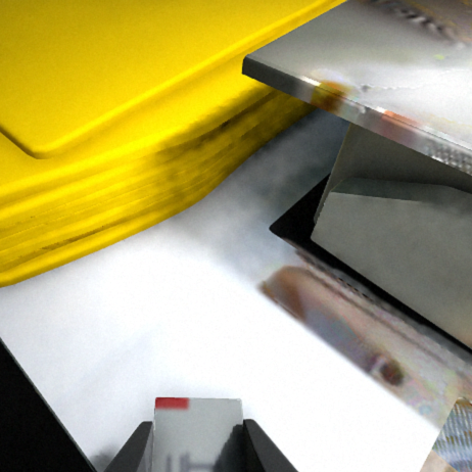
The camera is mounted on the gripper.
Q: To get my fingers lined up with the sewing machine component located at 459,283, which way and how far do I move sideways?
A: 8.8 centimetres right
Q: Is the sewing machine component located at 459,283 still farther away than 1.3 centimetres along the line the tool tip is pointing? Answer yes or no.
A: Yes
